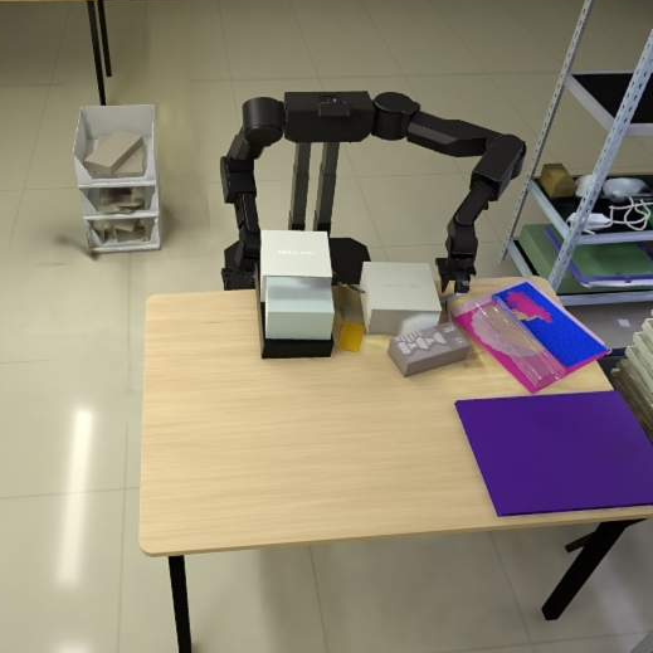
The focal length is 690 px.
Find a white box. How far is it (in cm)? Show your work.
Position in the image: (389, 310)
Edge pixels: (362, 304), (434, 284)
Size in the image = sqrt((434 - 362)**2 + (304 - 284)**2) = 75 px
Actual size ~ 20.7 cm
Depth = focal length * actual size / size in the image = 690 * 20.7 / 75 = 190.4 cm
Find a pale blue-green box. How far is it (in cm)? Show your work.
Position in the image: (283, 318)
Edge pixels: (265, 308), (333, 308)
Size in the image = 333 - 265 = 68 px
Actual size ~ 17.3 cm
Depth = focal length * actual size / size in the image = 690 * 17.3 / 68 = 175.5 cm
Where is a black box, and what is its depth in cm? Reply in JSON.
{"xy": [268, 344], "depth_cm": 181.1}
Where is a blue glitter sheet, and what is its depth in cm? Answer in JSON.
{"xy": [556, 332], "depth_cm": 193.7}
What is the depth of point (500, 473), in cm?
158.5
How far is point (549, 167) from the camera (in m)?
2.847
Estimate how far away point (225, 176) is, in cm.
237.4
